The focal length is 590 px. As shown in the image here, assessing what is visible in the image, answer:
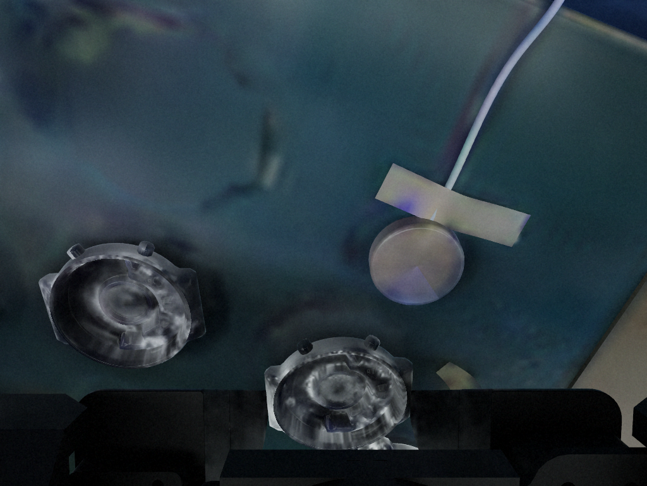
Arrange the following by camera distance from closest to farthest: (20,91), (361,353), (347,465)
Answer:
(347,465) → (20,91) → (361,353)

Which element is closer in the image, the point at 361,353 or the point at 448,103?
the point at 448,103

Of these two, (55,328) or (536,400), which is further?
(55,328)

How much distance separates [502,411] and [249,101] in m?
0.104

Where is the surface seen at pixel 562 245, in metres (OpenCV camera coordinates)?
(0.076, 0.001, 0.188)

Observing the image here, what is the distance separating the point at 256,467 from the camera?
0.098 metres

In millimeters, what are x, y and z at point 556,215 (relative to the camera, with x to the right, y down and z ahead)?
(72, -9, 183)

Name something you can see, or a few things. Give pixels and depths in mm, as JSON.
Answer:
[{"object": "round puck", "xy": [409, 259], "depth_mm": 182}]

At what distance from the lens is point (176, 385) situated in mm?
216

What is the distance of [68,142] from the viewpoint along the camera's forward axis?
0.171 meters

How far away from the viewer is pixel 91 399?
129 mm

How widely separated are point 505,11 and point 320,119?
5.7cm

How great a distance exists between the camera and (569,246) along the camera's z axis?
18.9 cm

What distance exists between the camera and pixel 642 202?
0.181 m

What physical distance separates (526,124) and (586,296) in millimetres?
67

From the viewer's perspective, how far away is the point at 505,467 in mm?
97

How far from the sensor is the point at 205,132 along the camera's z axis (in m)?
0.169
